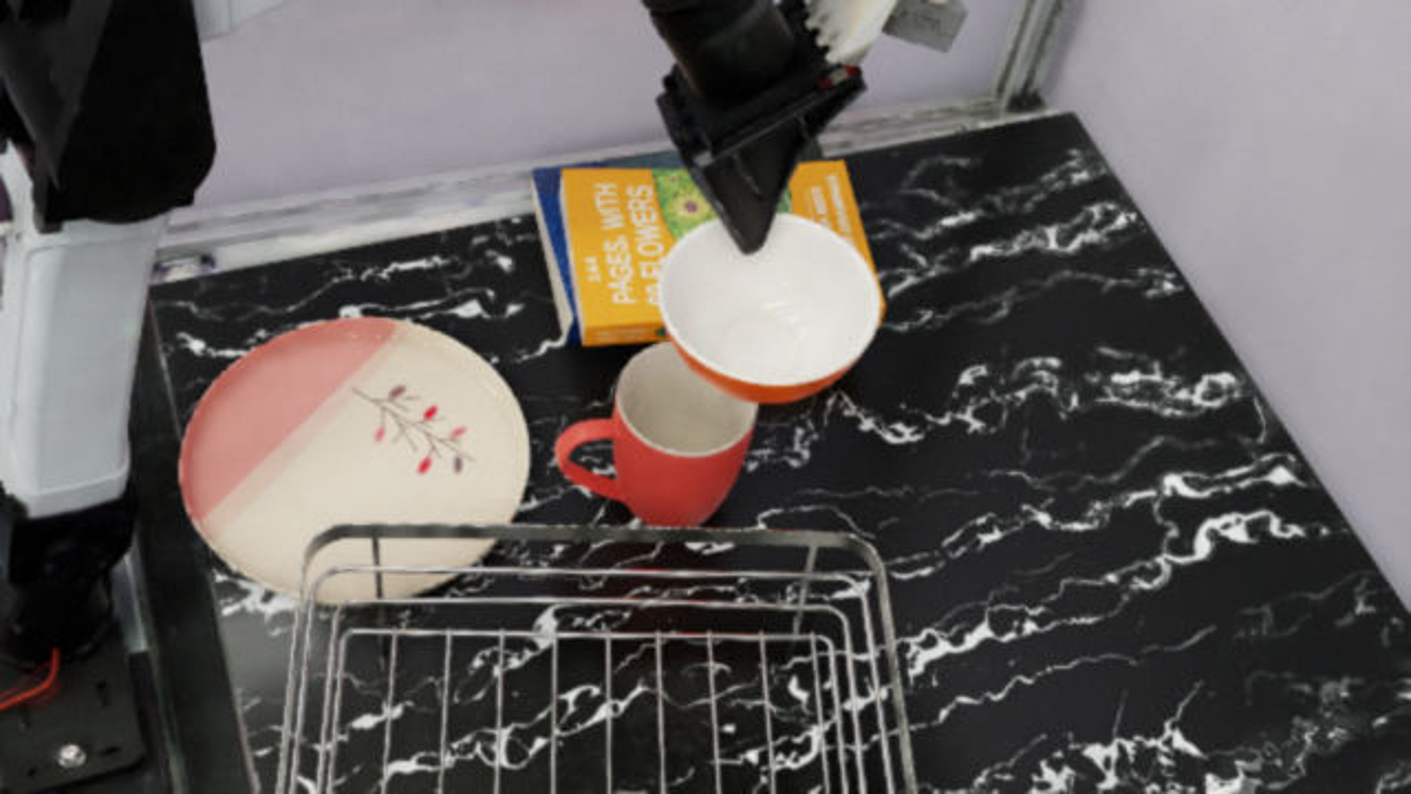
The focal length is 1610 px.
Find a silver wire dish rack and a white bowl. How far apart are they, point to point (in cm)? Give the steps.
Silver wire dish rack: pixel (486, 528), depth: about 85.1 cm
White bowl: pixel (748, 309), depth: about 89.9 cm
Offset across the image: about 18.3 cm
Depth offset = 89.9 - 85.1 = 4.8 cm
Distance = sqrt(offset across the image^2 + depth offset^2) = sqrt(18.3^2 + 4.8^2) = 18.9 cm
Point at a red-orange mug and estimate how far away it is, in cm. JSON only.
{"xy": [697, 468], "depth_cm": 91.5}
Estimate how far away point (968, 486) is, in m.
1.039
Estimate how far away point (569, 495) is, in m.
1.001
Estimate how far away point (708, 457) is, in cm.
90.9
